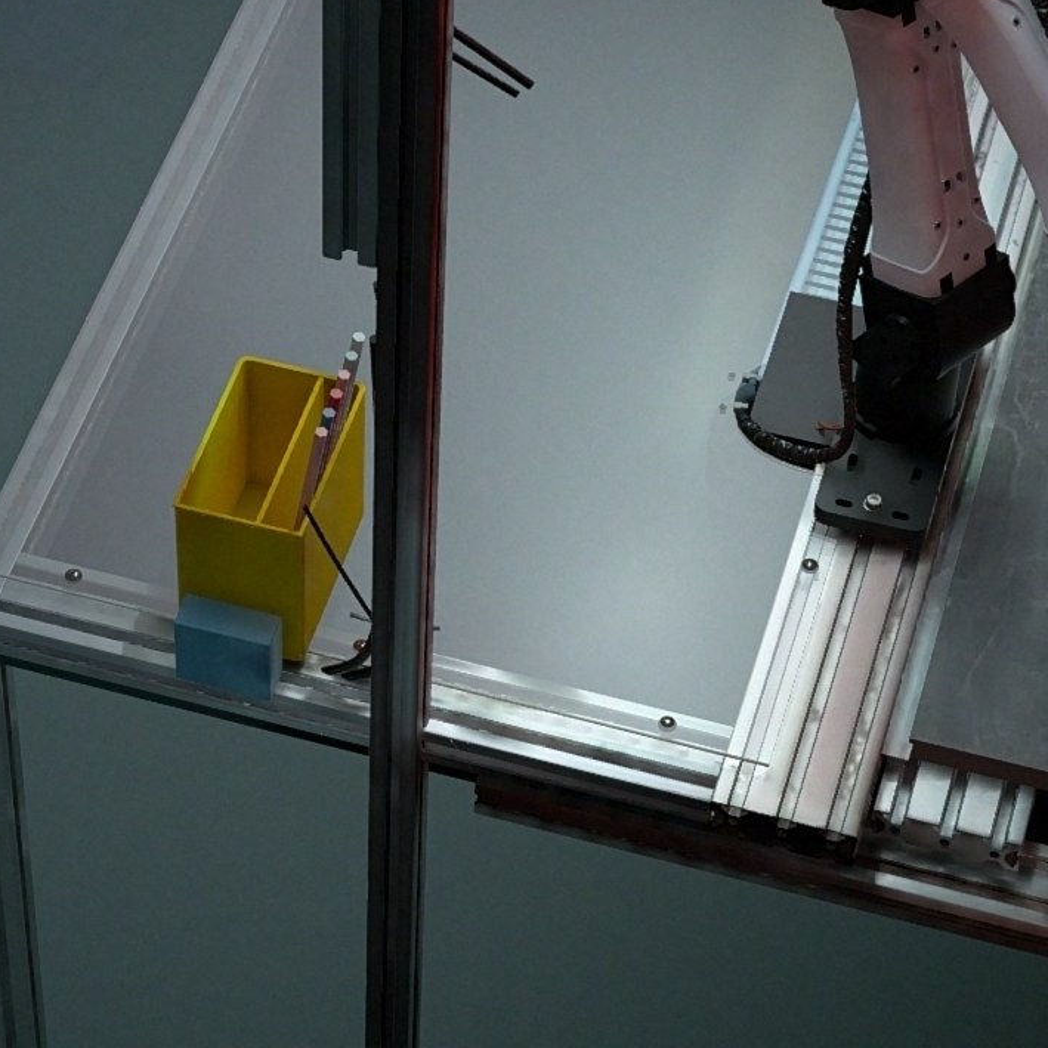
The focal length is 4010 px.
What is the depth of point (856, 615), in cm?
244.8
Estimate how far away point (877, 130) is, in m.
2.359
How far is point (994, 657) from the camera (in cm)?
242.5
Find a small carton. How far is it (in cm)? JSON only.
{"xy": [200, 648], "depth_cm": 238.8}
